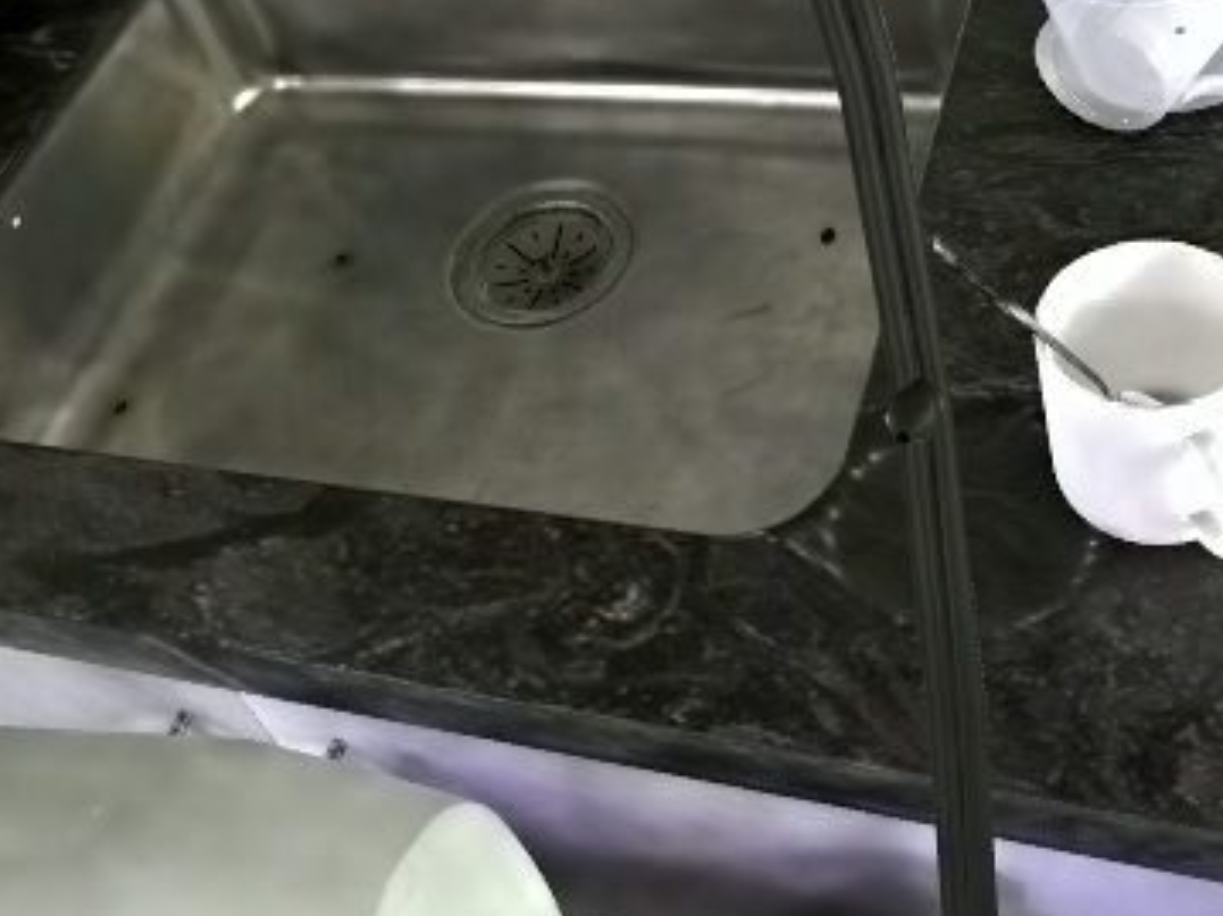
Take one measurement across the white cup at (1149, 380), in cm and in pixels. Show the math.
True size ~ 11.1 cm
Edge pixels: (1141, 544), (1157, 242)
Size in pixels = sqrt((1157 - 1141)**2 + (544 - 242)**2) = 302 px
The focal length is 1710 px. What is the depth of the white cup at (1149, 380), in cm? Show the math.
Distance from the camera = focal length * true size / size in pixels = 1710 * 11.1 / 302 = 62.9 cm
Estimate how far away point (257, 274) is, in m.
1.07
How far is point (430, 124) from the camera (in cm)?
113.0
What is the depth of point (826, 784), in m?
0.63
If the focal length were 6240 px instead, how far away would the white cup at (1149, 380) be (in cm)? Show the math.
Distance from the camera = focal length * true size / size in pixels = 6240 * 11.1 / 302 = 229.4 cm
